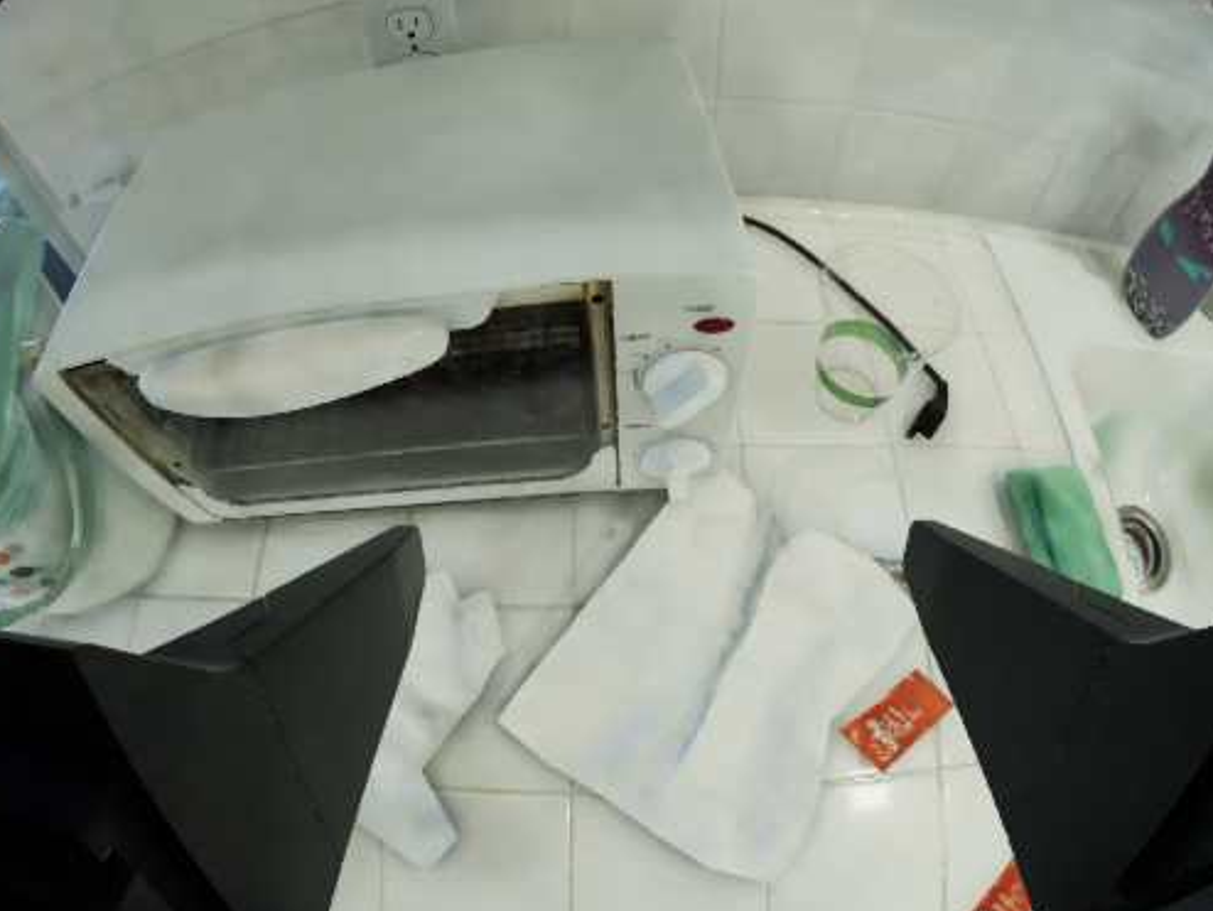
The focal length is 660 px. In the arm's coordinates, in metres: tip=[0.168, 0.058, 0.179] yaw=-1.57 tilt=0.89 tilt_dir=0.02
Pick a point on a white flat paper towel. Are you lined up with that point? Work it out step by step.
White flat paper towel: pixel (654, 698)
Where the gripper would land, going straight down: (640, 721)
Gap right in the picture ≈ 0.008 m
Gap up in the picture ≈ 0.012 m
Picture right, in the arm's axes = (cos(yaw), sin(yaw)) = (cos(-1.57), sin(-1.57)) = (0.001, -1.000)
Picture up, in the arm's axes = (-sin(yaw), cos(yaw)) = (1.000, 0.001)
Move = gap right × picture right + gap up × picture up = 0.008 × (0.001, -1.000) + 0.012 × (1.000, 0.001) = (0.012, -0.008) m
New position = tip + move = (0.168, 0.058) + (0.012, -0.008) = (0.180, 0.050) m
Distance to move = √(0.012² + (-0.008)²) = 0.014 m
Lined up (within 0.02 m)? 0.014 < 0.02, so yes
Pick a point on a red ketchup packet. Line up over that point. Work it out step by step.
Red ketchup packet: pixel (899, 715)
Where the gripper would land, going straight down: (640, 721)
Gap right in the picture ≈ 0.156 m
Gap up in the picture ≈ -0.006 m
Picture right, in the arm's axes = (cos(yaw), sin(yaw)) = (cos(-1.57), sin(-1.57)) = (0.001, -1.000)
Picture up, in the arm's axes = (-sin(yaw), cos(yaw)) = (1.000, 0.001)
Move = gap right × picture right + gap up × picture up = 0.156 × (0.001, -1.000) + (-0.006) × (1.000, 0.001) = (-0.006, -0.156) m
New position = tip + move = (0.168, 0.058) + (-0.006, -0.156) = (0.162, -0.098) m
Distance to move = √((-0.006)² + (-0.156)²) = 0.156 m
Lined up before moving (within 0.02 m)? 0.156 ≥ 0.02, so no
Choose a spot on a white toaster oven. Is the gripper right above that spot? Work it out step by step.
White toaster oven: pixel (224, 325)
Where the gripper would land, going straight down: (640, 721)
Gap right in the picture ≈ -0.177 m
Gap up in the picture ≈ 0.132 m
Picture right, in the arm's axes = (cos(yaw), sin(yaw)) = (cos(-1.57), sin(-1.57)) = (0.001, -1.000)
Picture up, in the arm's axes = (-sin(yaw), cos(yaw)) = (1.000, 0.001)
Move = gap right × picture right + gap up × picture up = -0.177 × (0.001, -1.000) + 0.132 × (1.000, 0.001) = (0.132, 0.177) m
New position = tip + move = (0.168, 0.058) + (0.132, 0.177) = (0.300, 0.235) m
Distance to move = √(0.132² + 0.177²) = 0.221 m
Lined up (within 0.02 m)? 0.221 ≥ 0.02, so no
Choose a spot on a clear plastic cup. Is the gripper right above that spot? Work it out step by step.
Clear plastic cup: pixel (875, 349)
Where the gripper would land, going straight down: (640, 721)
Gap right in the picture ≈ 0.137 m
Gap up in the picture ≈ 0.185 m
Picture right, in the arm's axes = (cos(yaw), sin(yaw)) = (cos(-1.57), sin(-1.57)) = (0.001, -1.000)
Picture up, in the arm's axes = (-sin(yaw), cos(yaw)) = (1.000, 0.001)
Move = gap right × picture right + gap up × picture up = 0.137 × (0.001, -1.000) + 0.185 × (1.000, 0.001) = (0.185, -0.137) m
New position = tip + move = (0.168, 0.058) + (0.185, -0.137) = (0.353, -0.079) m
Distance to move = √(0.185² + (-0.137)²) = 0.230 m
Lined up (within 0.02 m)? 0.230 ≥ 0.02, so no
